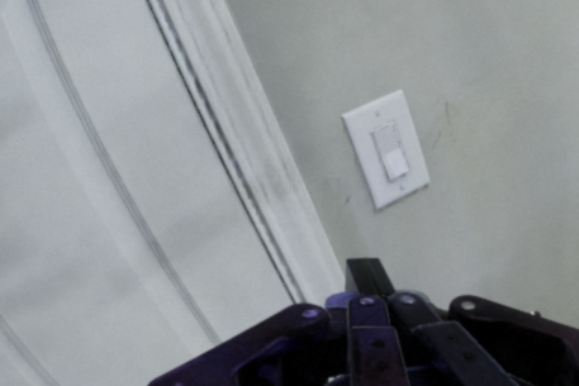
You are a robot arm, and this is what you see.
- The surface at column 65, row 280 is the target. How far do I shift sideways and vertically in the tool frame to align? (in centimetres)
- 30 centimetres to the left, 12 centimetres down
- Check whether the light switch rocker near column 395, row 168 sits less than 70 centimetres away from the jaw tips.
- Yes
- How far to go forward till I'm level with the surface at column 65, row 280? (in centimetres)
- ~26 centimetres
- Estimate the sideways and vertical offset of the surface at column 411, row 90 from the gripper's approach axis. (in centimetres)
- 12 centimetres to the right, 9 centimetres up
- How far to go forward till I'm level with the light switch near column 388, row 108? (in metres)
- ~0.30 metres
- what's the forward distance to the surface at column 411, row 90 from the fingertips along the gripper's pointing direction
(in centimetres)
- ~31 centimetres
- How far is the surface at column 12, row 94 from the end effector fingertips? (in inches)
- ~16 inches
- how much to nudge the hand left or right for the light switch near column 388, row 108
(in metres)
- 0.09 metres to the right
